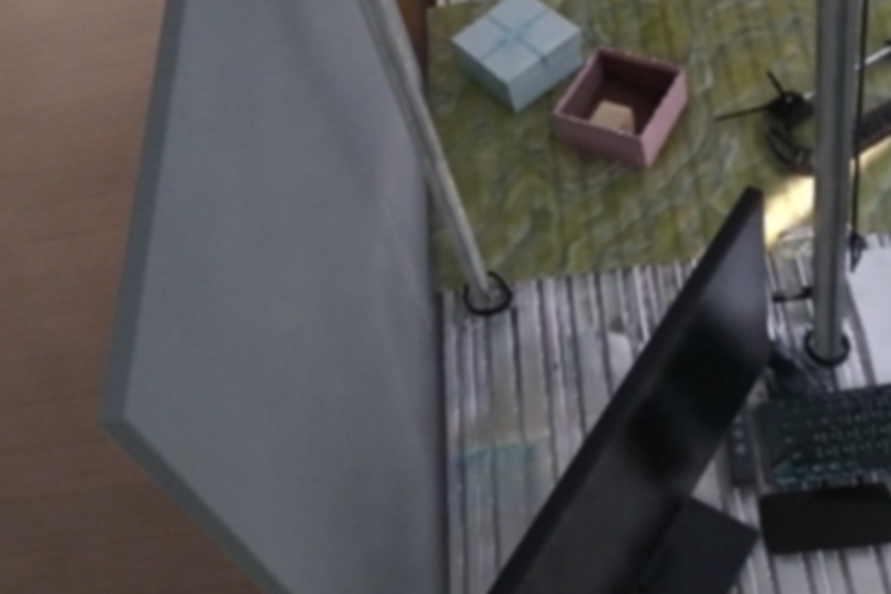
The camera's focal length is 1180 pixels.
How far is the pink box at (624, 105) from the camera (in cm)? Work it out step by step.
Actual span: about 16.5 cm
Edges: (568, 89), (674, 121)
Span in the image = sqrt((674 - 568)^2 + (121 - 89)^2) = 111 px
Depth = focal length * actual span / span in the image = 1180 * 16.5 / 111 = 175.4 cm
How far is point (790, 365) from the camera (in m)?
1.48
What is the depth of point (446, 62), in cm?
199.1
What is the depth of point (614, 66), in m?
1.84
